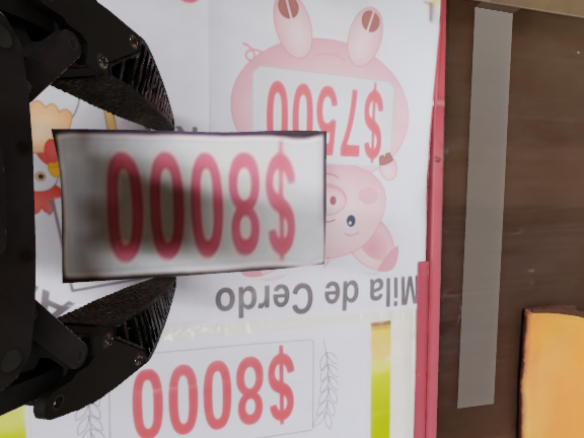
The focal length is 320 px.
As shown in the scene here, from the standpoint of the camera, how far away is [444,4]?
0.322m

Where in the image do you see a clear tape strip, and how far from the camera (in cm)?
(495, 52), 35.2 cm

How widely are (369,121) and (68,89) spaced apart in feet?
0.802

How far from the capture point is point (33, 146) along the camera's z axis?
0.230 metres

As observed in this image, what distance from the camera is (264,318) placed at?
291 millimetres

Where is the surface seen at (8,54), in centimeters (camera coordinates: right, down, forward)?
(-5.9, -3.4, 6.4)

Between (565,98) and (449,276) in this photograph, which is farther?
(565,98)

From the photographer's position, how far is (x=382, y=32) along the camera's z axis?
297 mm

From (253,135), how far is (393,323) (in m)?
0.238

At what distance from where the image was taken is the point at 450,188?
34.9 cm

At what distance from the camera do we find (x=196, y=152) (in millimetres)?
187

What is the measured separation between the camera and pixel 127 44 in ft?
0.410

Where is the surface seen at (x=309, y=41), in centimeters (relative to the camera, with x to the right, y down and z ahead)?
(1.5, -15.4, 27.8)

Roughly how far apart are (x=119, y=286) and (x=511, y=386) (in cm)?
43.8

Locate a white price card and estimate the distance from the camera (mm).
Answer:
(126, 180), 180 mm

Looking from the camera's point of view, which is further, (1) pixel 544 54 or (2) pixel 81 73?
(1) pixel 544 54

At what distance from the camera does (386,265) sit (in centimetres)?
31.9

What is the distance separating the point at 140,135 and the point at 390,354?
0.298 metres

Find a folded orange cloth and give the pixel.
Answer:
(551, 388)

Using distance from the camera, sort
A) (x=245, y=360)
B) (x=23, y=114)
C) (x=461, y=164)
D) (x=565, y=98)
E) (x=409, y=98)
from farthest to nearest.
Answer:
(x=565, y=98) → (x=461, y=164) → (x=409, y=98) → (x=245, y=360) → (x=23, y=114)
